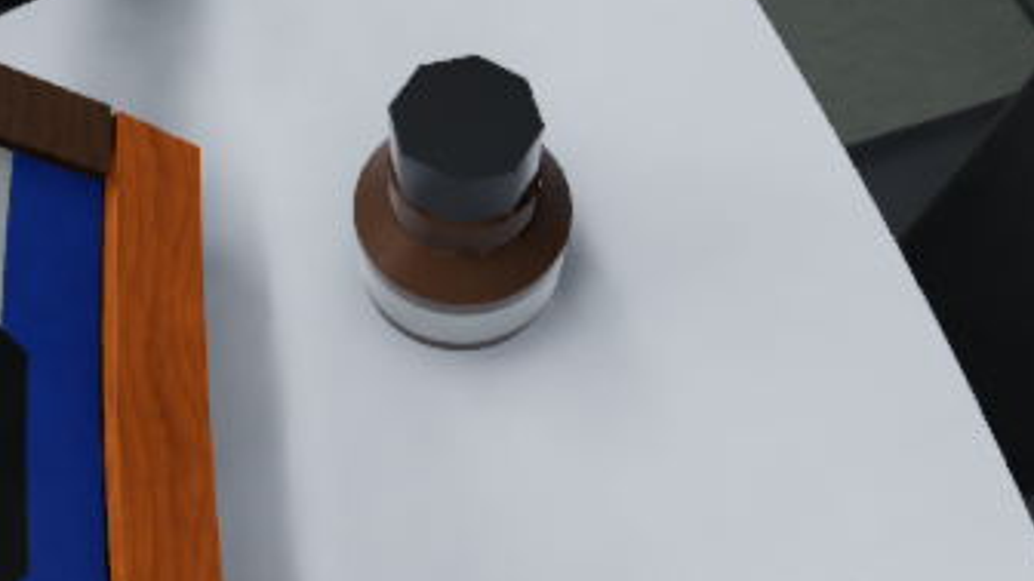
(1) Can I get the width of the stopper?
Solution: 32 mm.
